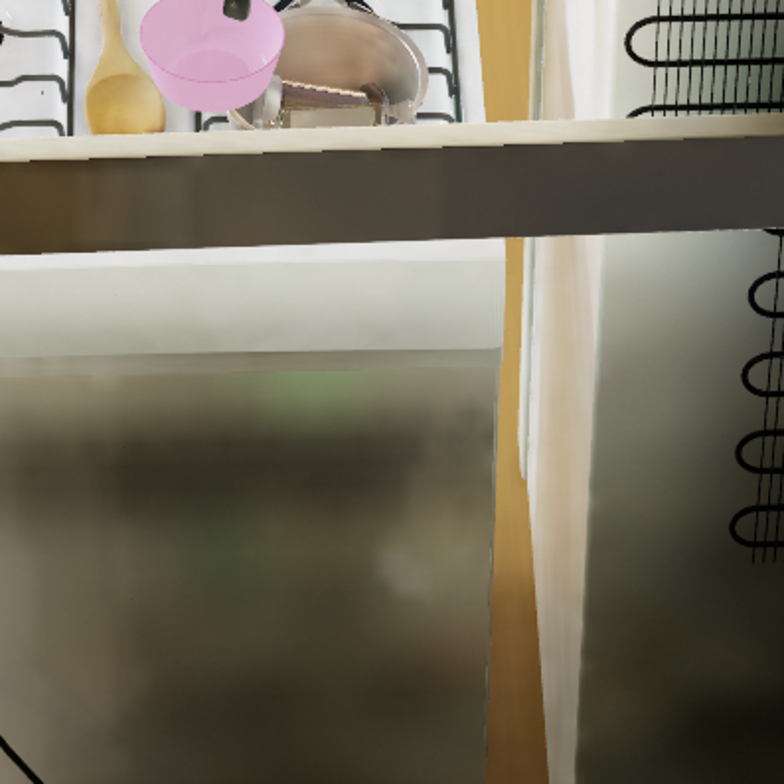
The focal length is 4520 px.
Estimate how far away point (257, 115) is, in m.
3.81
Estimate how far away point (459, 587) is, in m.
3.92
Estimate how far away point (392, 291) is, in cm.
365.3
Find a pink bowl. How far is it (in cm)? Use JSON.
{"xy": [196, 26], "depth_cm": 375.8}
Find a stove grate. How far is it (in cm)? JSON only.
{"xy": [70, 58], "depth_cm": 396.3}
